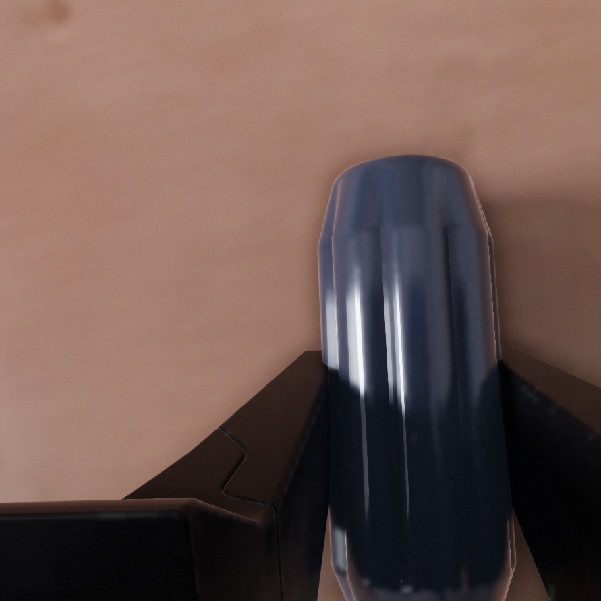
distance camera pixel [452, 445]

8.6 centimeters

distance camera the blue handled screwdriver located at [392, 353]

8.9 centimeters

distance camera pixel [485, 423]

8.8 centimeters

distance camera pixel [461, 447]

8.8 centimeters

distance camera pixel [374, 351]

9.0 centimeters

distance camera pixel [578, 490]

7.4 centimeters

